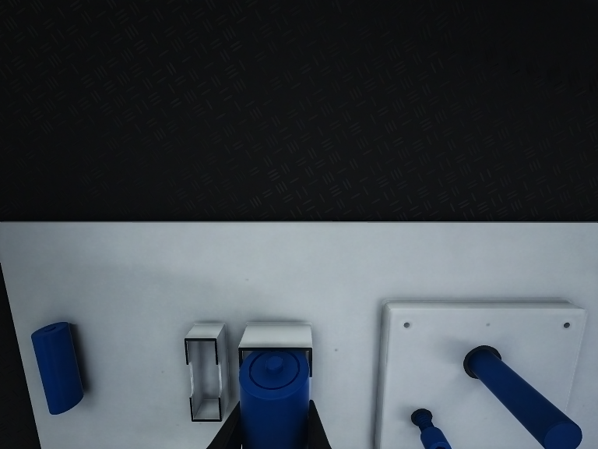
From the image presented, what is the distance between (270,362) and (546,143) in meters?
0.19

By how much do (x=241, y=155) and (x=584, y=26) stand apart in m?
0.20

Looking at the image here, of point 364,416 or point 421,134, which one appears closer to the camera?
point 421,134

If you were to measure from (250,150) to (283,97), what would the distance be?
3.3 cm

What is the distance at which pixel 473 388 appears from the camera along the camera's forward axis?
13.2cm

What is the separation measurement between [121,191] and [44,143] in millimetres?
48

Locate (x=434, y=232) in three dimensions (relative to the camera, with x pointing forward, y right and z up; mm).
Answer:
(127, 77, -5)

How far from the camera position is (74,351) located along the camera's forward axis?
13.6 cm

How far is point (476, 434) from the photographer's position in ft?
0.45

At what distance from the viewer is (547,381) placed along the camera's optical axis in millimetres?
132

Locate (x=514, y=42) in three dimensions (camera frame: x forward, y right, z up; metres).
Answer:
(0.119, 0.115, 0.097)

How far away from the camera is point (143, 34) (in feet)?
0.38

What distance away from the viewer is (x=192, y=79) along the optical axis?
11.9 cm

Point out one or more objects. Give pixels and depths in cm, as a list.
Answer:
- thin blue cylinder (57, 347): 12.6 cm
- blue peg (553, 418): 9.0 cm

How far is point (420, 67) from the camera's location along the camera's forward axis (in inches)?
4.66

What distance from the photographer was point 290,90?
0.12 meters
